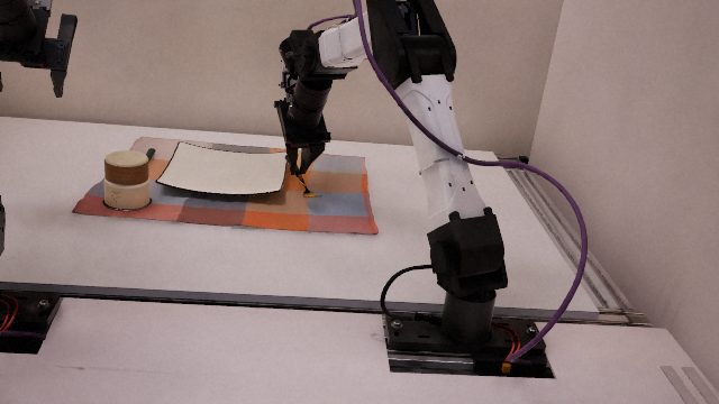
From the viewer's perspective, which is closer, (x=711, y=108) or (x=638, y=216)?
(x=711, y=108)

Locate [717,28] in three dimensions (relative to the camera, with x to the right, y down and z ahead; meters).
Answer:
(0.469, -0.227, 1.048)

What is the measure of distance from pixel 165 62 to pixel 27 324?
846 mm

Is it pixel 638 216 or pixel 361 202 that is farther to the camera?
pixel 361 202

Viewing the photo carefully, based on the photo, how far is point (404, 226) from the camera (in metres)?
1.36

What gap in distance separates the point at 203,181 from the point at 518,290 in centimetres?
59.6

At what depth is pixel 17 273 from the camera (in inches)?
42.84

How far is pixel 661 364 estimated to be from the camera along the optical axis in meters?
1.02

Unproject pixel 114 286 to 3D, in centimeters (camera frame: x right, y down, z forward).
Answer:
(-33.1, 11.4, 107.9)

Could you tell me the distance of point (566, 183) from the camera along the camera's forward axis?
1.57 metres

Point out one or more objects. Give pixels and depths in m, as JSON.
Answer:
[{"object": "white square plate", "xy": [220, 177], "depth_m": 1.457}, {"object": "cream cup", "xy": [127, 194], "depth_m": 1.289}]

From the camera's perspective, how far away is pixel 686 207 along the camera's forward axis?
109.2 cm

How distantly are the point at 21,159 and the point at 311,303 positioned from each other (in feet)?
2.29

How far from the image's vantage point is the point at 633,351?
1.04 meters

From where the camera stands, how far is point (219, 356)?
3.084 feet

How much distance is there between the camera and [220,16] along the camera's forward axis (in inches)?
64.53

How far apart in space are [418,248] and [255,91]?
2.015ft

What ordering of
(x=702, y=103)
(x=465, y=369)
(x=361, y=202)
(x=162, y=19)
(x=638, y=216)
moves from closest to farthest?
(x=465, y=369)
(x=702, y=103)
(x=638, y=216)
(x=361, y=202)
(x=162, y=19)
